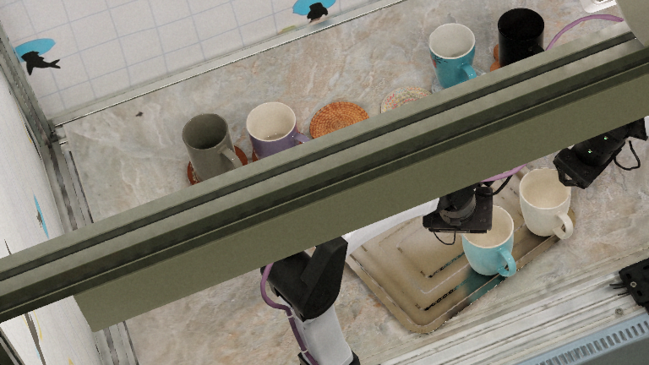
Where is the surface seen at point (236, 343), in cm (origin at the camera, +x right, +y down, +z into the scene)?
(-14.2, 26.0, 208.8)

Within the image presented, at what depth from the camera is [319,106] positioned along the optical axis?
2.358m

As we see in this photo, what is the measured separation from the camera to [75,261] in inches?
40.73

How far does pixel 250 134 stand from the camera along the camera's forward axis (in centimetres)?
221.2

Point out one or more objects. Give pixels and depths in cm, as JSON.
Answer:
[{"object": "white cup", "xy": [548, 216], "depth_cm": 205.9}, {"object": "blue cup", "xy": [446, 64], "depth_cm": 225.4}]

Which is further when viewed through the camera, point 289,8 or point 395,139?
point 289,8

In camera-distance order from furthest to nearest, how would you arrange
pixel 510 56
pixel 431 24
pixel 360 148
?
pixel 431 24 → pixel 510 56 → pixel 360 148

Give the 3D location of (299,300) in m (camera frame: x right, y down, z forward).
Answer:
(-0.032, 0.151, 1.654)

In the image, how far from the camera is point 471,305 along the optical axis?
2.076 metres

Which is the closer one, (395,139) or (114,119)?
(395,139)

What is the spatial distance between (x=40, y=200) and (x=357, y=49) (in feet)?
2.185

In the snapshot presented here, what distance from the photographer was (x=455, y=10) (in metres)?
2.454

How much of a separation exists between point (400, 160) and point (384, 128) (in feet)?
0.101

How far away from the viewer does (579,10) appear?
2416mm

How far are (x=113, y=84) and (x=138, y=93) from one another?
0.049m

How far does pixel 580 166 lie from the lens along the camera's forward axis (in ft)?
6.424

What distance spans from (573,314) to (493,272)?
14.2cm

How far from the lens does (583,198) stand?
7.118 ft
